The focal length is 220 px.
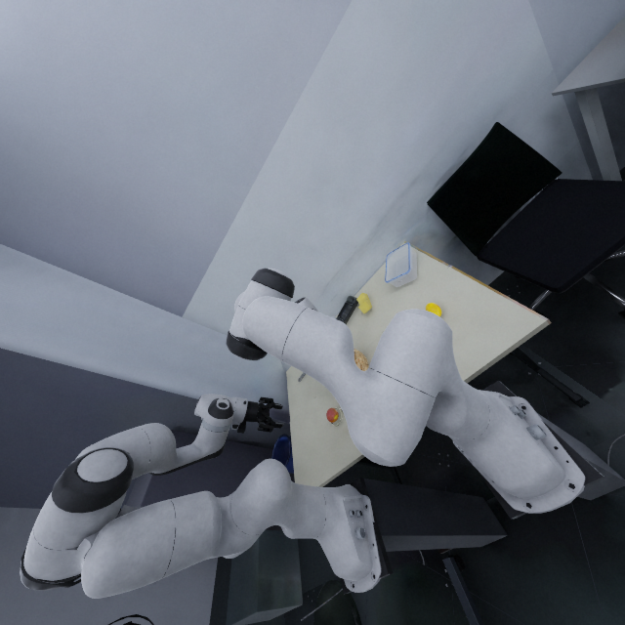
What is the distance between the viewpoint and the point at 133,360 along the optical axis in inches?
42.23

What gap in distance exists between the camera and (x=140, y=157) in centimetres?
90.3

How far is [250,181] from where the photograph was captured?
1.004m

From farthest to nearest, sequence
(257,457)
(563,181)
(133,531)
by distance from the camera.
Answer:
(257,457)
(563,181)
(133,531)

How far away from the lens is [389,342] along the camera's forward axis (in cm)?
35.9

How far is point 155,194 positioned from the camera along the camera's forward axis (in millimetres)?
978

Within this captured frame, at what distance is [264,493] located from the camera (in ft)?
1.596

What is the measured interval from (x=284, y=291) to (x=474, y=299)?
0.704 meters

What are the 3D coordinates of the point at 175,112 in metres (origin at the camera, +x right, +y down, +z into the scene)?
(-0.519, -0.755, 0.848)

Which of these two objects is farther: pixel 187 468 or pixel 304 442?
pixel 187 468

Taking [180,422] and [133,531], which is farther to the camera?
[180,422]

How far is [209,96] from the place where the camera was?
0.839m

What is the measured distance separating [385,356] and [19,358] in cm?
205.9

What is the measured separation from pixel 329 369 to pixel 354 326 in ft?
3.112

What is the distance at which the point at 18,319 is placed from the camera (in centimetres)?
91.3

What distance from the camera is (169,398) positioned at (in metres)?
1.669

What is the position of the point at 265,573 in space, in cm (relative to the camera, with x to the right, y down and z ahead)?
(-33.9, 187.2, 160.8)

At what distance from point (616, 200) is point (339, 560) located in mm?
1531

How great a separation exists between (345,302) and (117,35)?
4.477ft

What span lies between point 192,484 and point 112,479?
1.649 m

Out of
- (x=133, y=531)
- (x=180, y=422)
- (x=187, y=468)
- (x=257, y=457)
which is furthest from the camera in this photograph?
(x=257, y=457)

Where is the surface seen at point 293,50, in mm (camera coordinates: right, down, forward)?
(-69, -945, 808)
